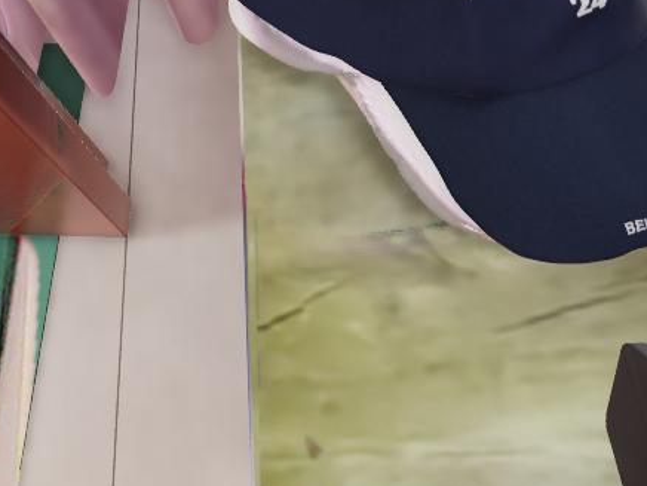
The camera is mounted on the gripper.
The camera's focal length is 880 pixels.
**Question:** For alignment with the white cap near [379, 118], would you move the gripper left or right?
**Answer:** Right.

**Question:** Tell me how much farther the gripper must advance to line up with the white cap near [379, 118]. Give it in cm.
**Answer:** Approx. 28.4 cm.

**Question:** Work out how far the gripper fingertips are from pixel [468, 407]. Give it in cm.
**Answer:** Approx. 32.7 cm.

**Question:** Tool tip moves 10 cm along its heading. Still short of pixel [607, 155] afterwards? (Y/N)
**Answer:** Y.

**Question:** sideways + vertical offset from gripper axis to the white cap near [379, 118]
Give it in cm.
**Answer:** 6.0 cm right, 9.9 cm down.

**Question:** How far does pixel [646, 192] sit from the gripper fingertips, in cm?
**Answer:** Approx. 31.3 cm.

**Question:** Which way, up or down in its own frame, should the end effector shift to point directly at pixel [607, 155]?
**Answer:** Down.

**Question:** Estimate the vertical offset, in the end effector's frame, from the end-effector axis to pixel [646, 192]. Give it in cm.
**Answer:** 11.2 cm down.

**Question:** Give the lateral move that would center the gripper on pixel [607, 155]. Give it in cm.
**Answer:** 15.2 cm right.

